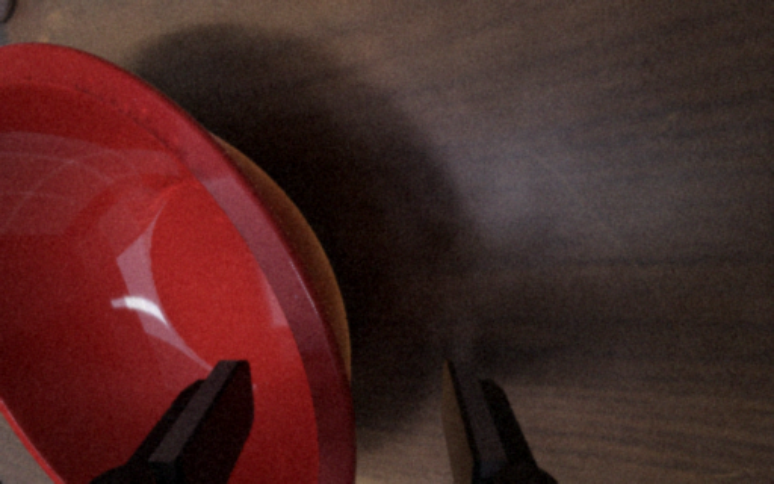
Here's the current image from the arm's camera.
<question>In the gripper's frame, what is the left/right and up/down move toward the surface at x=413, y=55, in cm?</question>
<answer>Aligning the claw with the surface at x=413, y=55 in the tool frame takes 1.8 cm to the right and 8.9 cm up.</answer>
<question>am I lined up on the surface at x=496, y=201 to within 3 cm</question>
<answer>no</answer>
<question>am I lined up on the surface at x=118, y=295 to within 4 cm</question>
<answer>no</answer>
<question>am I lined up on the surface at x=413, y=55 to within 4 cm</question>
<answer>no</answer>
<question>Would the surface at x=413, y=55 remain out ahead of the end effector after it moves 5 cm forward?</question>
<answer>no</answer>
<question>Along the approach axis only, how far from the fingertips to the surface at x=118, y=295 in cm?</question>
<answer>To be level with the surface at x=118, y=295, the gripper must still advance 6.8 cm.</answer>
